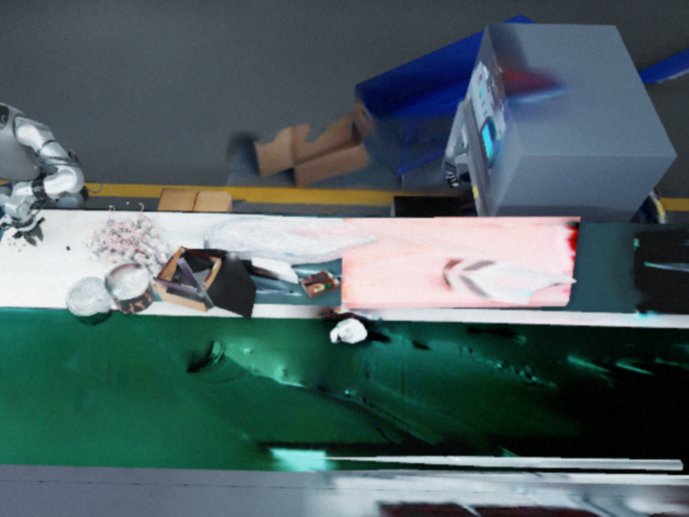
### I'd like to know the distance between point x=318, y=249 and the round shallow container at x=80, y=295.
Approximately 0.75 m.

### From the camera, how far is point x=364, y=412?
The camera is 1.62 m from point x=364, y=412.

### Can you estimate how far the small white box at x=285, y=273 is from the pink rectangular slab at x=542, y=259?
roughly 0.83 m

### Where along the depth axis is the metal can at x=127, y=285, counting from the camera?
1.72 m.

### depth of the open brown cardboard box at x=164, y=280
Looks like 1.67 m.

### Estimate the distance that separates the clear plastic bag at x=293, y=238 and the open brown cardboard box at x=164, y=280.
approx 0.43 m

### If you stretched a string from point x=436, y=253 straight to the metal can at x=127, y=285, how long would it be?
My estimate is 0.96 m.

### How far does the pink rectangular slab at x=542, y=259 lie from the point of view of this shot?
Its depth is about 1.91 m.

